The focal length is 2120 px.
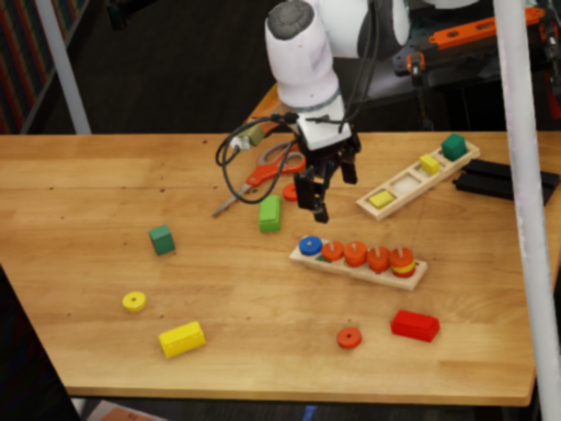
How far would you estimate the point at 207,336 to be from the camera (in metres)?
3.19

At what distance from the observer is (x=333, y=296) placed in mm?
3200

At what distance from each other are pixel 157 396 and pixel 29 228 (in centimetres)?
47.8

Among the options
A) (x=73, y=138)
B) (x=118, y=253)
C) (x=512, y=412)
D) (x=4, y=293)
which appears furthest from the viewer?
(x=512, y=412)

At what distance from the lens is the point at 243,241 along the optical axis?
10.960ft

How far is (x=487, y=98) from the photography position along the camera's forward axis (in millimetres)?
3603

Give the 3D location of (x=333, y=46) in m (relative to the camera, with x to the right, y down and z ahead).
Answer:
(0.075, -0.233, 3.017)

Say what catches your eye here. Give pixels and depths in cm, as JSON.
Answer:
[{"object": "wooden peg board", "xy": [343, 270], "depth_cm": 322.4}, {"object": "wooden tray", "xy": [397, 185], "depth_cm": 336.3}, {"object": "red toy brick", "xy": [427, 325], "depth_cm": 307.5}, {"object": "black slab", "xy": [487, 179], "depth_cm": 331.4}, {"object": "green toy brick", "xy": [271, 216], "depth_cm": 333.5}, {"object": "scissors", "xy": [260, 177], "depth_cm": 344.1}]

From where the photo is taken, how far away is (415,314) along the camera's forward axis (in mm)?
3098

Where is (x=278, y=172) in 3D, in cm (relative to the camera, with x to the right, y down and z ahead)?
(-0.2, -5.4, 301.2)

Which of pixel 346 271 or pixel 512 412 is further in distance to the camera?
pixel 512 412

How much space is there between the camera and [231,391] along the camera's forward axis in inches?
121.70

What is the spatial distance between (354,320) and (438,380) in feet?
0.63

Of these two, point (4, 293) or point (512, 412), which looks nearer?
point (4, 293)

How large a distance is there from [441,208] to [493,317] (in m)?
0.27

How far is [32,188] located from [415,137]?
649 millimetres

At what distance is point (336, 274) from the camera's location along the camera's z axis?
3237mm

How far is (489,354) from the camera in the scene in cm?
304.0
